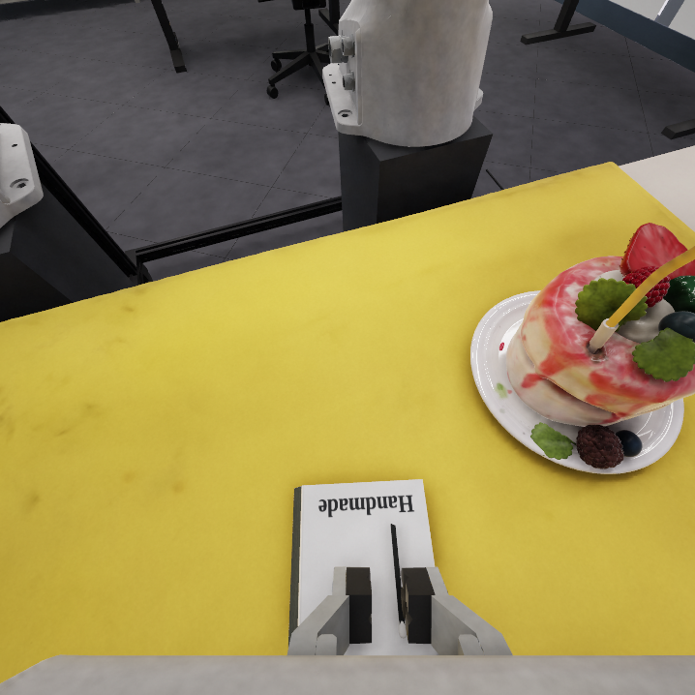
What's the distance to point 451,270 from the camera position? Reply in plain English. The camera sees point 451,270 at a depth of 0.260 m.
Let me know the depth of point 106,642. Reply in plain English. Seen from the camera, point 106,642 lies at a depth of 0.152 m.
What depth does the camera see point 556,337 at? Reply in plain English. The range from the camera to point 556,337 is 0.156 m.
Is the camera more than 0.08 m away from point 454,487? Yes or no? yes
